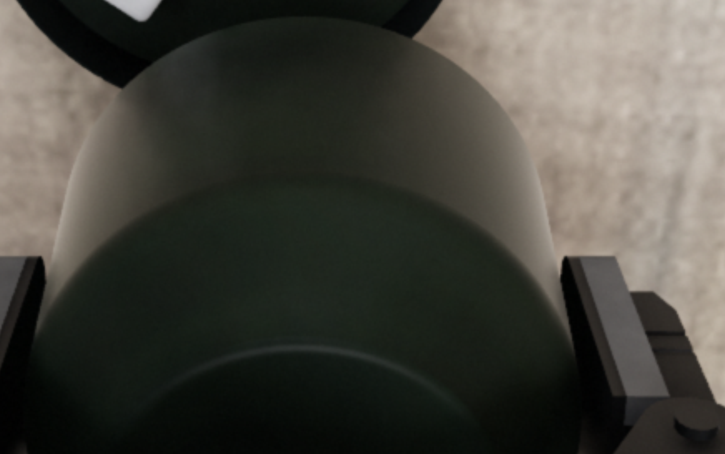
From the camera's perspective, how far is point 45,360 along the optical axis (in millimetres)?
177

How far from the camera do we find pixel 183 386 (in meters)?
0.163

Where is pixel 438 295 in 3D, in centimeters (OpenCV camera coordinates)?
(0.9, 0.8, 16.8)

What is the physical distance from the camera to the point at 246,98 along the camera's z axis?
0.190m

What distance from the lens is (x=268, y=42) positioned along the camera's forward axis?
0.205 metres

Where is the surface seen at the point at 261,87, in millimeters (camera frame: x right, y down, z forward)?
(-13, -19, 193)

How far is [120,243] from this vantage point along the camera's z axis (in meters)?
0.172

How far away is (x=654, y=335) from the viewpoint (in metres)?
0.193

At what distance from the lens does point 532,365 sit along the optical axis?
175mm

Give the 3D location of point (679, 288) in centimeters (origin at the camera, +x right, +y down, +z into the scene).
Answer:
(6.3, 1.2, 29.4)

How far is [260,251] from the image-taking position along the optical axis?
0.545ft

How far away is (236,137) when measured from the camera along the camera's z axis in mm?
181
